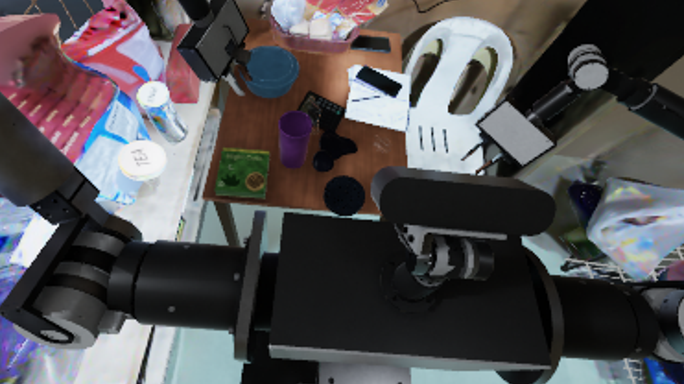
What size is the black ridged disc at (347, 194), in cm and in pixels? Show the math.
Real size ≈ 11.4 cm
Opposite edges: (324, 194), (364, 194)
Size in pixels = 364 − 324 = 40 px
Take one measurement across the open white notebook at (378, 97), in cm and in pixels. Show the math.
Real size ≈ 21.0 cm
Opposite edges: (350, 92), (411, 103)
Size in pixels = √((411 − 350)² + (103 − 92)²) = 62 px
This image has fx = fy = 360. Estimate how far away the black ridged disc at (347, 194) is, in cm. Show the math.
Depth = focal length × real size ÷ size in pixels = 360 × 11.4 ÷ 40 = 102.6 cm
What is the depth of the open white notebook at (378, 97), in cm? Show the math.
Depth = focal length × real size ÷ size in pixels = 360 × 21.0 ÷ 62 = 121.9 cm
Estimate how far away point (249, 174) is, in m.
1.017
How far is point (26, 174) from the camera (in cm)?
44.7
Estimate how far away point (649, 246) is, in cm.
129.3
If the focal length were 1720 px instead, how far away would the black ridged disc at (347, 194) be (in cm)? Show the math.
Depth = focal length × real size ÷ size in pixels = 1720 × 11.4 ÷ 40 = 490.2 cm
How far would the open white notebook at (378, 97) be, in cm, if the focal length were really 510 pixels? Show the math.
Depth = focal length × real size ÷ size in pixels = 510 × 21.0 ÷ 62 = 172.7 cm
